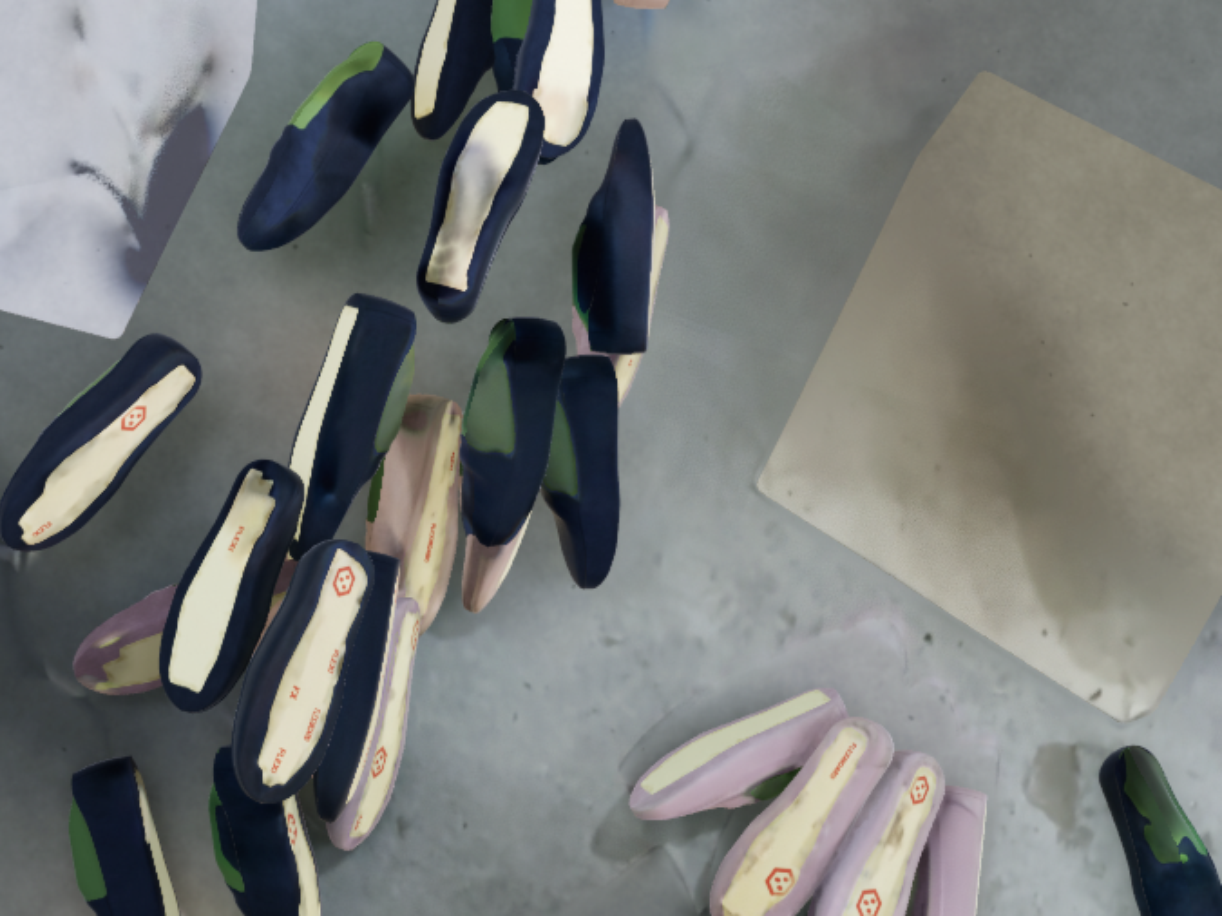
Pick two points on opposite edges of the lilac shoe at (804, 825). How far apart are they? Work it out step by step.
Real size ≈ 7.9 cm
Endpoints: (771, 803), (839, 849)
Apparent size = sqrt((839 - 771)^2 + (849 - 803)^2) = 82 px
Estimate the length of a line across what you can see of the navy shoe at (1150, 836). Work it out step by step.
Real size ≈ 7.4 cm
Endpoints: (1122, 846), (1192, 824)
Apparent size = sqrt((1192 - 1122)^2 + (846 - 824)^2) = 73 px
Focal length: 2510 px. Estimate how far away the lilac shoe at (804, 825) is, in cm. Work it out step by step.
Depth = focal length * real size / apparent size = 2510 * 7.9 / 82 = 241.8 cm
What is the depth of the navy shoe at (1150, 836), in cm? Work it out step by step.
Depth = focal length * real size / apparent size = 2510 * 7.4 / 73 = 254.4 cm
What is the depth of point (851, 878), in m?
2.411
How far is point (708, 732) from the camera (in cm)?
250.7
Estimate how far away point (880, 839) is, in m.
2.434
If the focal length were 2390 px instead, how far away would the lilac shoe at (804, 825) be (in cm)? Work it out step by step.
Depth = focal length * real size / apparent size = 2390 * 7.9 / 82 = 230.3 cm
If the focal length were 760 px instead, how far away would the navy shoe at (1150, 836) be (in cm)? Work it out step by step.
Depth = focal length * real size / apparent size = 760 * 7.4 / 73 = 77.0 cm
